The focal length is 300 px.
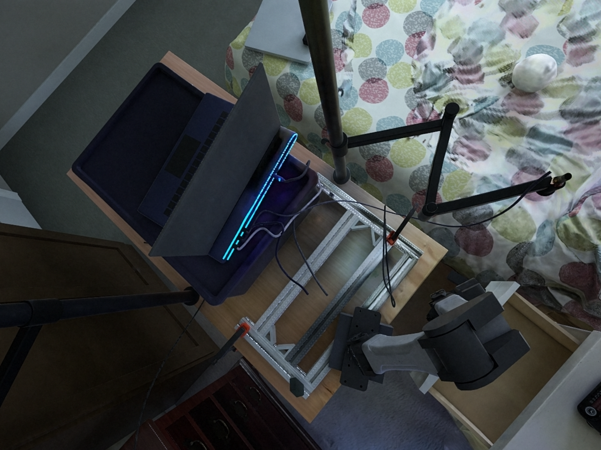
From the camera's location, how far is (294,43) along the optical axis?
4.250ft

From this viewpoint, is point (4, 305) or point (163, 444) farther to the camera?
point (163, 444)

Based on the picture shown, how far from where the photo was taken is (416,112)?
3.846ft

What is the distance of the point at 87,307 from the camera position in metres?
0.565

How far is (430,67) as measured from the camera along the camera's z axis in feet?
3.909

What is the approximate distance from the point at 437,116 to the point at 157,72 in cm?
98.4

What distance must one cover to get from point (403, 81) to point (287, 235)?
840 millimetres

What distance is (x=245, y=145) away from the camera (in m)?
0.577

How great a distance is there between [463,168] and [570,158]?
0.353 metres

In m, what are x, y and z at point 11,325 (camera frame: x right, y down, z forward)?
(-0.432, 0.150, 0.448)

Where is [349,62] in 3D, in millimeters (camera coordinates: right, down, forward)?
(207, -687, 1260)

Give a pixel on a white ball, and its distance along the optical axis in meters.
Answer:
[544,70], 0.986 meters

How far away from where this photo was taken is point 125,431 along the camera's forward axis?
4.000 ft

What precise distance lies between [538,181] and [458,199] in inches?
4.77

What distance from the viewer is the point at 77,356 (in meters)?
0.951

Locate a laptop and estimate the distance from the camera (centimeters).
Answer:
(201, 175), 47.9 centimeters

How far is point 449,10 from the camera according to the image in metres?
1.214

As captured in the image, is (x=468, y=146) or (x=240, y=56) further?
(x=240, y=56)

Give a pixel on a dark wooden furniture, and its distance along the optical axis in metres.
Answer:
[273, 420], 1.288 metres
